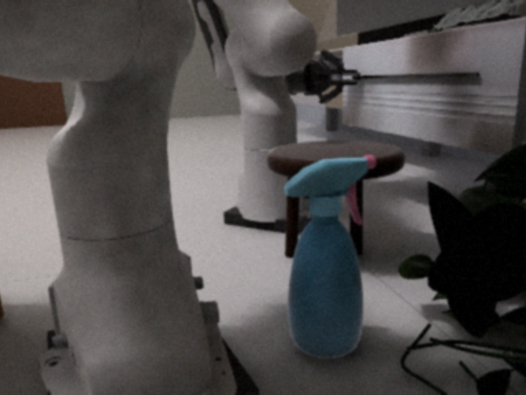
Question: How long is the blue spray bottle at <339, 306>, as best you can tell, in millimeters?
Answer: 152

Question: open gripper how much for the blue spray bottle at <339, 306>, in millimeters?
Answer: 79

